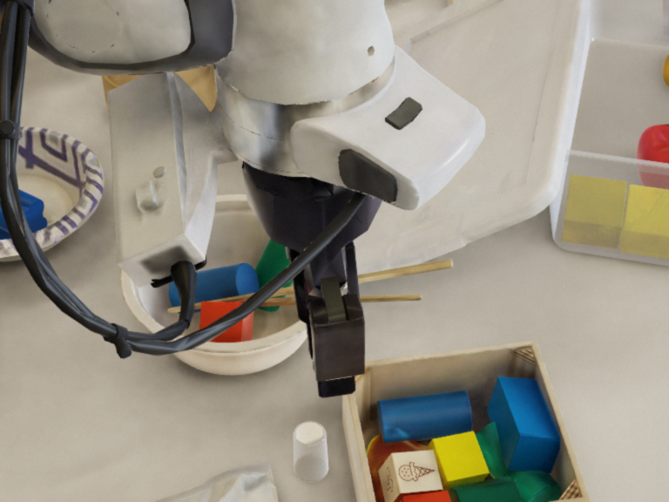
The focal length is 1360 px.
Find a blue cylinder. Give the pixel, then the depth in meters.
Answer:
[402, 426], 0.883 meters

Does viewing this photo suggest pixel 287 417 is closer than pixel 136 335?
No

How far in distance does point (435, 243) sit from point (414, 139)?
0.307m

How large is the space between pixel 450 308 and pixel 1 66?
0.548 m

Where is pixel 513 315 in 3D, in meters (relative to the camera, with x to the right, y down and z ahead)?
(0.131, 0.047, 0.989)

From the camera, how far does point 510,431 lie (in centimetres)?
84.9

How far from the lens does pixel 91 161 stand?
1.060 meters

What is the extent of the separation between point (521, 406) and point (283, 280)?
294 mm

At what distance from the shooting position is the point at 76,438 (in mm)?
914

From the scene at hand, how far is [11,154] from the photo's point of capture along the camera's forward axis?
1.645ft

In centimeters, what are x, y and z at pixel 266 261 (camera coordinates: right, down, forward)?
(-4.9, 0.7, 96.6)

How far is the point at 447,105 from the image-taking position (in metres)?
0.648

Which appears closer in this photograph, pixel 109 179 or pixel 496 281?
pixel 496 281

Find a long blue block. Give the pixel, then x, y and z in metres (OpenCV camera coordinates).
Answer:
(525, 426), at (0.119, 0.109, 0.840)

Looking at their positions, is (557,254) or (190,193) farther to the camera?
(557,254)

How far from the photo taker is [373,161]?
0.624 meters

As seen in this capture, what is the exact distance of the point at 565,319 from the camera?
98.5cm

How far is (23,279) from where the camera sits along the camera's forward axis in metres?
1.023

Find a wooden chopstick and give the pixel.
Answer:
(384,275)

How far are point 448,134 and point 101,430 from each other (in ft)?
1.294

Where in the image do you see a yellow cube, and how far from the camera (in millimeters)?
(466, 462), 840 millimeters
